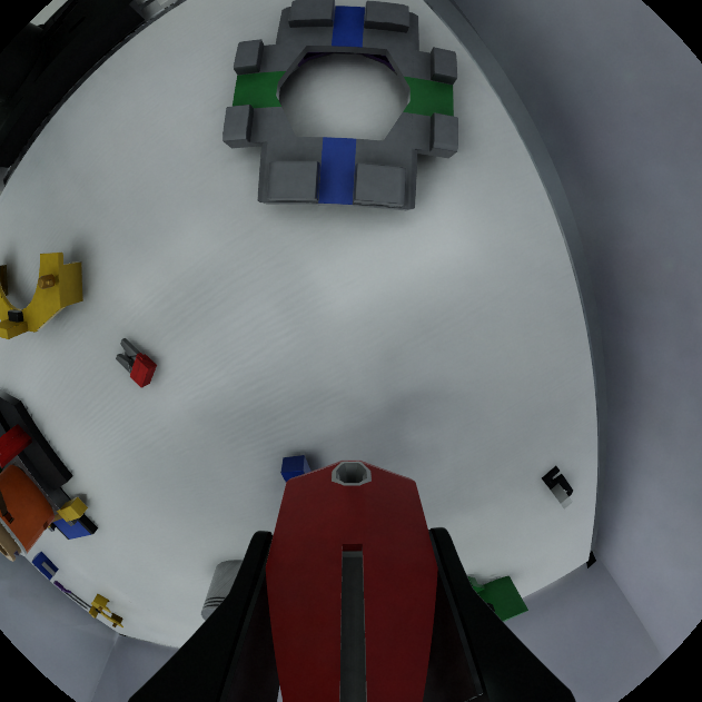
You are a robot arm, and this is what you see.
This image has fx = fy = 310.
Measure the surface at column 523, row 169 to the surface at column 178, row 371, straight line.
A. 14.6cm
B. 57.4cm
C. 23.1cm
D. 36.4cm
C
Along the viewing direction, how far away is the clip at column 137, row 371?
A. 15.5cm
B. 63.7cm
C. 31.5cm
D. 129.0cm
A
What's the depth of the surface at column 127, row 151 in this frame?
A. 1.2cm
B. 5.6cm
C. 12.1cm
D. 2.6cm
C
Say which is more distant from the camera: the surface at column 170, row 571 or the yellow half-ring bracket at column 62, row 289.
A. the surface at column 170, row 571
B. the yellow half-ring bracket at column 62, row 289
A
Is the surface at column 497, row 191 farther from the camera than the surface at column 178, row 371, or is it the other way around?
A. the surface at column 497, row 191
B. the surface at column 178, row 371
B
